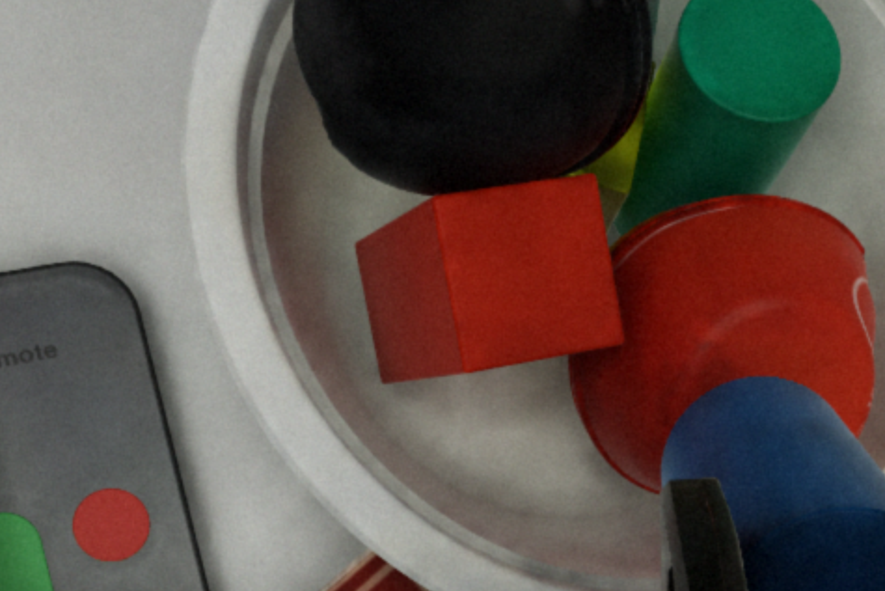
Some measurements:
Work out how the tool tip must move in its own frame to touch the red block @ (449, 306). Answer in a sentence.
It's 5.0cm to the left, 1.2cm up and 6.5cm forward.
